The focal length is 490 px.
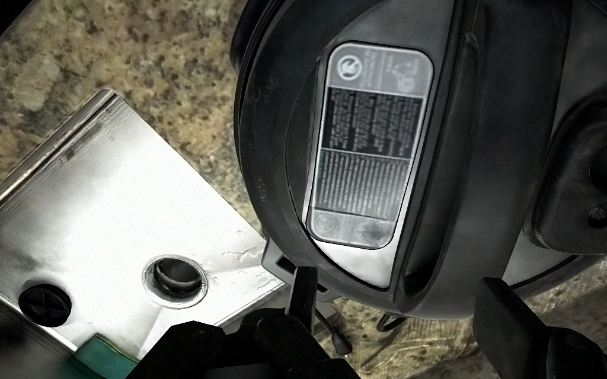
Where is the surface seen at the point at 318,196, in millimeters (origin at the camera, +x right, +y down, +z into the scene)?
(8, 4, 252)

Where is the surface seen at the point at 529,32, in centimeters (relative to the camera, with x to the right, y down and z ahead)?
(8.2, -5.7, 17.7)

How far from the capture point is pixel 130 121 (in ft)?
2.131

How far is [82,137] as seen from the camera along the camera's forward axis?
0.664 meters

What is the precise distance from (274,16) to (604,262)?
489 millimetres

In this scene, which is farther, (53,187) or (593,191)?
(53,187)

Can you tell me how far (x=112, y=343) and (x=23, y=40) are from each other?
1.911ft

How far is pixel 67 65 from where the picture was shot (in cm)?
46.2

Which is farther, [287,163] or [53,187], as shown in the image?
[53,187]

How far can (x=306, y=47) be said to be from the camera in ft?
0.710

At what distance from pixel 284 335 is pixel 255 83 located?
0.150m

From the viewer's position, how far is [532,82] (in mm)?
176

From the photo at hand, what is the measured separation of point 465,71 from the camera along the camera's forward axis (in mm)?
205

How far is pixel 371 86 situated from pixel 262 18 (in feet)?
0.237

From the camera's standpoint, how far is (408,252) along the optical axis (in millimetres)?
255

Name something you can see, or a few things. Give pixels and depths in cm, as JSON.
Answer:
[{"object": "black sink drain stopper", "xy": [45, 307], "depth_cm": 79.6}]

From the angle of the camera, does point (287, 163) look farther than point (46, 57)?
No

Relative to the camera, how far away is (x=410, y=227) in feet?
0.825
